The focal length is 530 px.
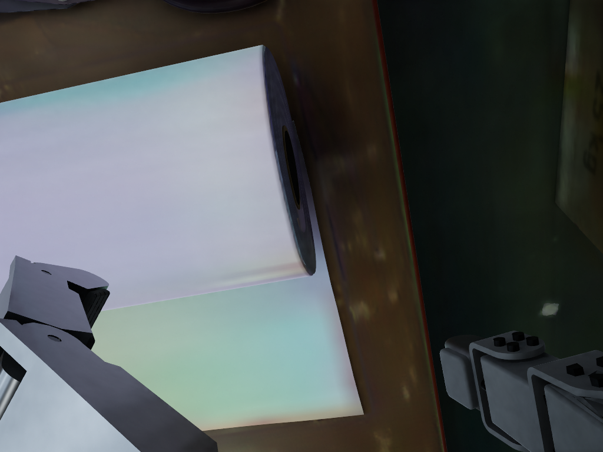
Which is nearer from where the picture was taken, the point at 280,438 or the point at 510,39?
the point at 280,438

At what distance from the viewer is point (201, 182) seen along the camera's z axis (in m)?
0.267

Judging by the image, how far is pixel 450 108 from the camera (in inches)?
49.67

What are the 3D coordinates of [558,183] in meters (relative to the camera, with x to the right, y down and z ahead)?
(0.649, -0.106, 1.339)

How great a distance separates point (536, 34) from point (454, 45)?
0.180 m

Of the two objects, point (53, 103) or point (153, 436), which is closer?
point (153, 436)

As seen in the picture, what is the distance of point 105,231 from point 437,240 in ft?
4.099

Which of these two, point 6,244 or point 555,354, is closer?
point 6,244

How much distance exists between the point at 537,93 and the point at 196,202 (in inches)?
46.71

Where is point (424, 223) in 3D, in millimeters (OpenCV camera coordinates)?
(328, -7, 1409)

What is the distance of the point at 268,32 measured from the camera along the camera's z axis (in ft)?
1.196

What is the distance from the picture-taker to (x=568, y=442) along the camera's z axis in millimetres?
134

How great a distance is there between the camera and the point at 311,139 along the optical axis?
0.401 meters

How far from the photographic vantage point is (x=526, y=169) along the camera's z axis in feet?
4.381

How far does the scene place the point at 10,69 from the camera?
0.377m

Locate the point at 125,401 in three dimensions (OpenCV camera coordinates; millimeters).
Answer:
(-33, 33, 98)

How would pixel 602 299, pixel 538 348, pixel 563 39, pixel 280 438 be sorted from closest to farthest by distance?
pixel 538 348
pixel 280 438
pixel 563 39
pixel 602 299

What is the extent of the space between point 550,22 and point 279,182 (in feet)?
3.761

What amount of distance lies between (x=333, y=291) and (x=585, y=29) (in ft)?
3.154

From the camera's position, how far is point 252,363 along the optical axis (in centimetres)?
50.6

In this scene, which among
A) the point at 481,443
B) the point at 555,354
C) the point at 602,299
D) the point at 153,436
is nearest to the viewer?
the point at 153,436

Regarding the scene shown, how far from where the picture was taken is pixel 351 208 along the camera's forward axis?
0.429 metres

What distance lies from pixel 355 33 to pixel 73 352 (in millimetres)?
313
